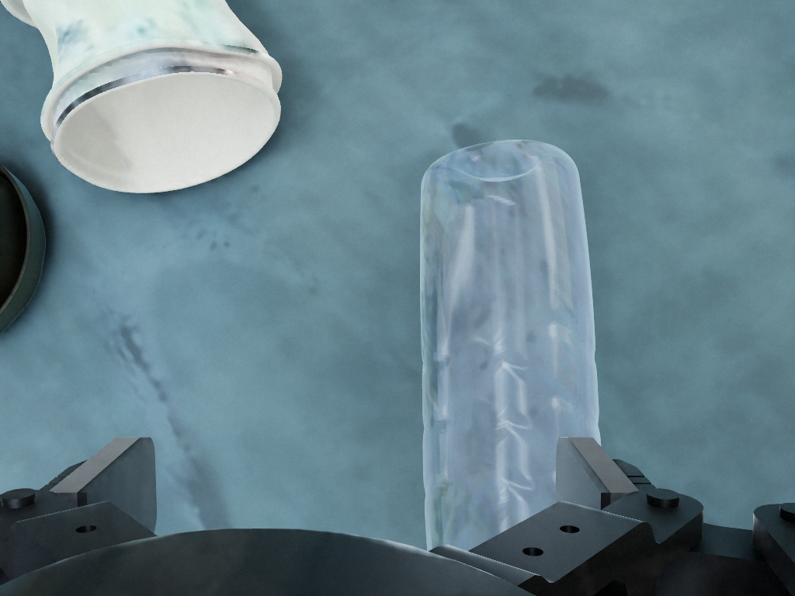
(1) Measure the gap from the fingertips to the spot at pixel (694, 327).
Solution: 16.8 cm
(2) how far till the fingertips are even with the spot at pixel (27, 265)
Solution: 12.2 cm
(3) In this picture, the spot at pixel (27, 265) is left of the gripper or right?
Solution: left
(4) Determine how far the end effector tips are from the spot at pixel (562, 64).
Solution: 20.2 cm
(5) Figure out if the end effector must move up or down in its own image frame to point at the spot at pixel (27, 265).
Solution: up
